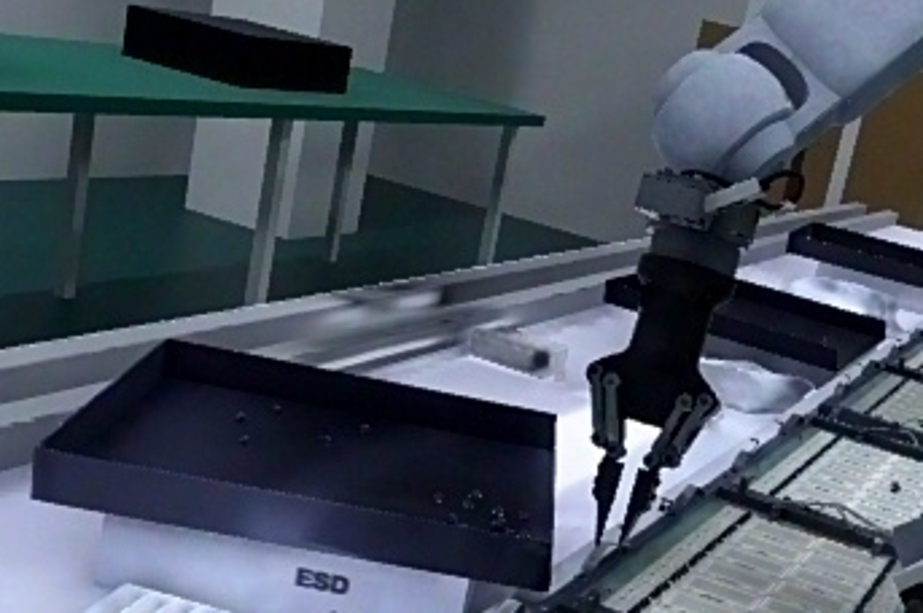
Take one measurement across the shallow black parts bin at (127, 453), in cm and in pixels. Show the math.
Physical size ≈ 38.4 cm
Edges: (72, 414), (554, 500)
Size in the image = √((554 − 72)² + (500 − 414)²) = 490 px
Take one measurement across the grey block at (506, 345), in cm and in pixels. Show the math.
Physical size ≈ 12.9 cm
Edges: (471, 334), (564, 365)
Size in the image = √((564 − 471)² + (365 − 334)²) = 98 px
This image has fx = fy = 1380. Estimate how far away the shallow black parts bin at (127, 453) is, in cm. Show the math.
Distance from the camera = focal length × physical size ÷ size in the image = 1380 × 38.4 ÷ 490 = 108.1 cm
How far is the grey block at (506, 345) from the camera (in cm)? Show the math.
Distance from the camera = focal length × physical size ÷ size in the image = 1380 × 12.9 ÷ 98 = 181.7 cm
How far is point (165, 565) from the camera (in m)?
0.987
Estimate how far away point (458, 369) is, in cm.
174.9
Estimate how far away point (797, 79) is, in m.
0.953
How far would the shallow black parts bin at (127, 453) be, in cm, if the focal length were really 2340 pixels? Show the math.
Distance from the camera = focal length × physical size ÷ size in the image = 2340 × 38.4 ÷ 490 = 183.4 cm
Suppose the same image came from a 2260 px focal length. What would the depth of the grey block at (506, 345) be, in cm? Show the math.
Distance from the camera = focal length × physical size ÷ size in the image = 2260 × 12.9 ÷ 98 = 297.5 cm
